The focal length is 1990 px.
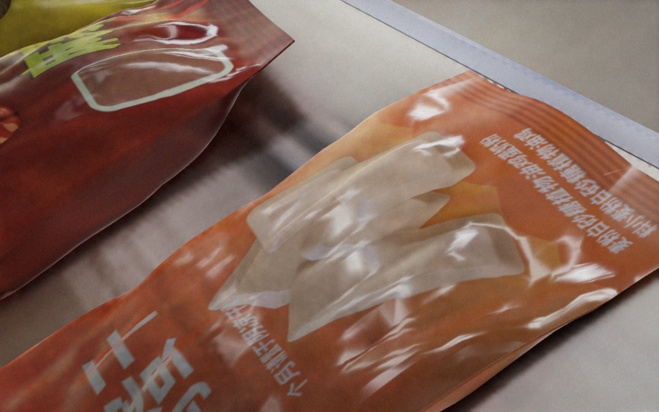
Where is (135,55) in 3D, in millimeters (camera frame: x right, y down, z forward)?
(-58, -45, 591)

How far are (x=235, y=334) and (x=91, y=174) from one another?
0.14m

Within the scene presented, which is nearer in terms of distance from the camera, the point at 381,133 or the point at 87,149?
the point at 381,133

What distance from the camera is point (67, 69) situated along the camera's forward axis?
1.954ft

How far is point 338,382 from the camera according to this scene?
1.376ft

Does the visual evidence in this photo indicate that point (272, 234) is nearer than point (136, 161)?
Yes

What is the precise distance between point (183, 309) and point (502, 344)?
9.9 centimetres

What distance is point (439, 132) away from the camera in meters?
0.50

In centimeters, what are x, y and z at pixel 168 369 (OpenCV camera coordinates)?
(-3.7, 3.8, 45.9)

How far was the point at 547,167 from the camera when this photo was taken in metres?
0.46

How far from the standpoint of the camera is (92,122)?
58.0 centimetres

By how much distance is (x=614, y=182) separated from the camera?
45.3 cm

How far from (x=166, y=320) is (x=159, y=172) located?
0.12 metres

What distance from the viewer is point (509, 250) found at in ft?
1.44

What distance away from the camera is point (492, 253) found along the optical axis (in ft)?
1.44

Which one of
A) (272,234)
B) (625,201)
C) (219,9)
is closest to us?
(625,201)

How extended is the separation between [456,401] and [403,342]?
1.7 centimetres

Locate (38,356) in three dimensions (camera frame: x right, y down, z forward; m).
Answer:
(-0.075, 0.039, 0.515)

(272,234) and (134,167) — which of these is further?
(134,167)

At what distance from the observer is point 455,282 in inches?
16.93

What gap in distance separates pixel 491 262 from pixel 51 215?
0.619 ft

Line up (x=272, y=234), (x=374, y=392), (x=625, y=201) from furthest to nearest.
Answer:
(x=272, y=234), (x=625, y=201), (x=374, y=392)

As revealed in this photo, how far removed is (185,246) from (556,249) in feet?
0.40
